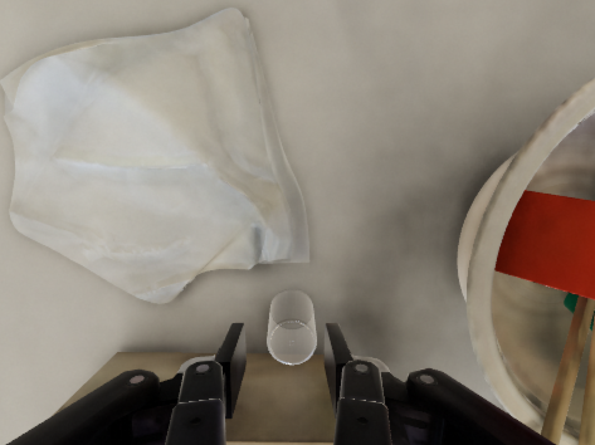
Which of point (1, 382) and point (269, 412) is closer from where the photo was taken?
point (269, 412)

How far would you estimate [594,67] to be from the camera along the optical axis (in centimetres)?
15.5

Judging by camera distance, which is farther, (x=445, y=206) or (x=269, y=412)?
(x=445, y=206)

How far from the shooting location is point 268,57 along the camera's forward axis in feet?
0.496

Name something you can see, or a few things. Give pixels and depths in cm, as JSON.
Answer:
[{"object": "white napkin", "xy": [130, 175], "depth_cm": 14.8}]

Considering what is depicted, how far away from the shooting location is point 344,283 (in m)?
0.164

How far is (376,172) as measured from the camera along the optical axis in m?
0.158

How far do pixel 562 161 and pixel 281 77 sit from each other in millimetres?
140

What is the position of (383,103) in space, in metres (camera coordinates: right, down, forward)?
(0.040, -0.055, 0.155)

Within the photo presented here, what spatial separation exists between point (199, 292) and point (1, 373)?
0.124 metres

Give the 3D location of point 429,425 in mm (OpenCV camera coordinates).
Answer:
(38, 58, 86)

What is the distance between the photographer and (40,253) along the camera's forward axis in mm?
159

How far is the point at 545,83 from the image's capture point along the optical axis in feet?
0.509

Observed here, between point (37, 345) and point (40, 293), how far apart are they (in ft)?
0.100

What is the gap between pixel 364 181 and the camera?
15.8 centimetres

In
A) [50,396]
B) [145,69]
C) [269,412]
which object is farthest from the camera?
[50,396]

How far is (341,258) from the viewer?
162 millimetres

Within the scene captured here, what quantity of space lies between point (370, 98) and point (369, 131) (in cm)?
1.5
